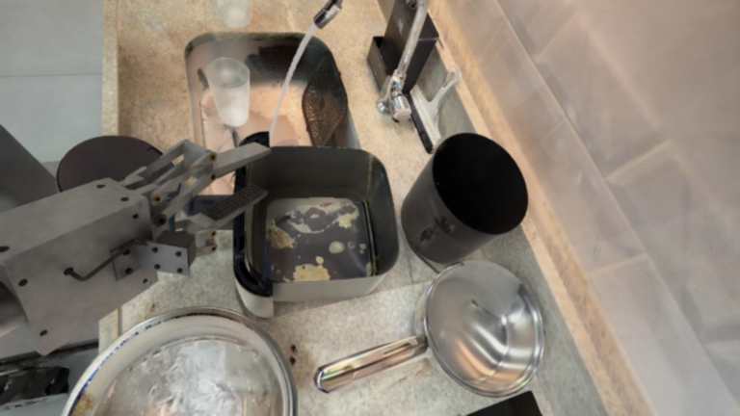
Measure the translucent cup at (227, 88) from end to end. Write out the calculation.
True span ≈ 14.4 cm
Endpoints: (227, 57), (227, 124)
Span in pixels = 124 - 57 = 67 px
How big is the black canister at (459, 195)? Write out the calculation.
True span ≈ 19.9 cm
Endpoints: (402, 228), (516, 163)
Span in pixels = sqrt((516 - 402)^2 + (228 - 163)^2) = 131 px
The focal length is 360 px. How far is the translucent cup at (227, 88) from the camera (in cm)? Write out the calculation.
Depth = focal length * true span / span in pixels = 360 * 14.4 / 67 = 77.4 cm
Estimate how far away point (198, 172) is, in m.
0.30
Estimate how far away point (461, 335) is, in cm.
55.3
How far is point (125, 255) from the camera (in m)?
0.25
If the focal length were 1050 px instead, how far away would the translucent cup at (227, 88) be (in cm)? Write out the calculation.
Depth = focal length * true span / span in pixels = 1050 * 14.4 / 67 = 225.7 cm
